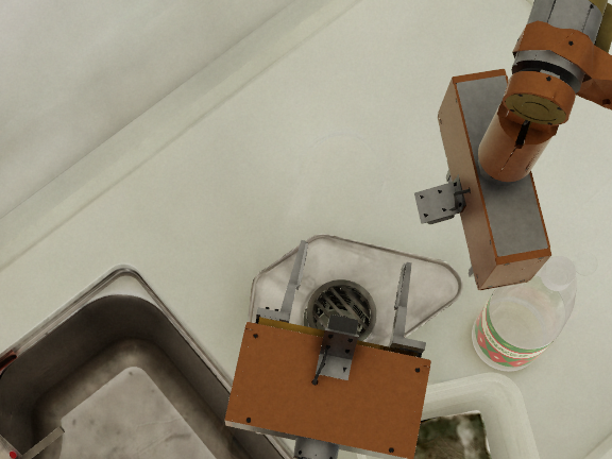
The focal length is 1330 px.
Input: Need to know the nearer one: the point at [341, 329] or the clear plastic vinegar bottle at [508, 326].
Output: The point at [341, 329]
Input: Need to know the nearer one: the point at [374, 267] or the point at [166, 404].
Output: The point at [374, 267]
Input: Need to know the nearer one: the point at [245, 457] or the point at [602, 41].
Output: The point at [602, 41]
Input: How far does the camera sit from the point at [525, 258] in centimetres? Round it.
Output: About 101 cm
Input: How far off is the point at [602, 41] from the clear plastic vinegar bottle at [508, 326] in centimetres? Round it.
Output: About 44 cm
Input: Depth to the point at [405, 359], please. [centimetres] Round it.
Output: About 109 cm
